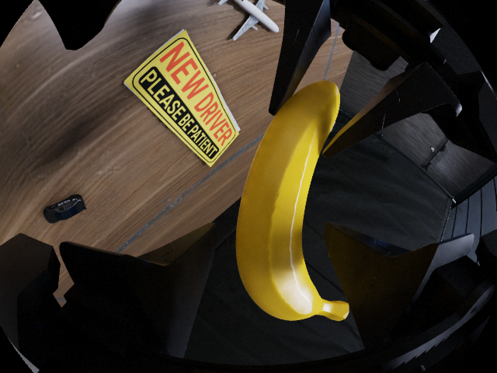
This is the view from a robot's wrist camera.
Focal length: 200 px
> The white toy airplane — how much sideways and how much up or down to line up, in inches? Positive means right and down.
-0.6, -9.3
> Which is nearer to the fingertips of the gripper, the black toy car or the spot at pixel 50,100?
spot at pixel 50,100
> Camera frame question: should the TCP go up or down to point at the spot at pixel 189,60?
up
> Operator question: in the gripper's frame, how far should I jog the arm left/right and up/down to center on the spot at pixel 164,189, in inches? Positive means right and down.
-7.5, 2.2
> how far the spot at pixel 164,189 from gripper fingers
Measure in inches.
12.8
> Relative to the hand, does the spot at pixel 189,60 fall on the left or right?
left
